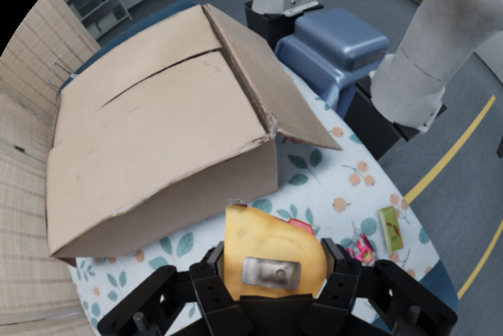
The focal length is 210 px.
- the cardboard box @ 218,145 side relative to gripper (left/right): left
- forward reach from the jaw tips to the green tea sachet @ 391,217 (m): 0.169
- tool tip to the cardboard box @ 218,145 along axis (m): 0.036
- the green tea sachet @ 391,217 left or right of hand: right
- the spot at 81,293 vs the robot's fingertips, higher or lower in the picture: lower
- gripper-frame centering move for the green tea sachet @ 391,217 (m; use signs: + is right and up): [0.199, -0.025]
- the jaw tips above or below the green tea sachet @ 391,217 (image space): below
